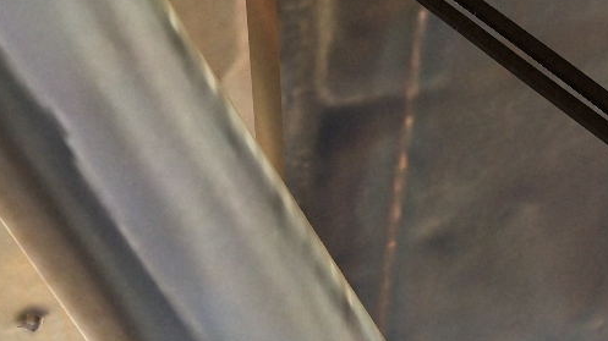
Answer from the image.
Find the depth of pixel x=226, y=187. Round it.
15 cm

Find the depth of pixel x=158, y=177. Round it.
15 cm

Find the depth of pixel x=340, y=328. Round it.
18 cm

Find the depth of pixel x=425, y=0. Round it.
14 cm

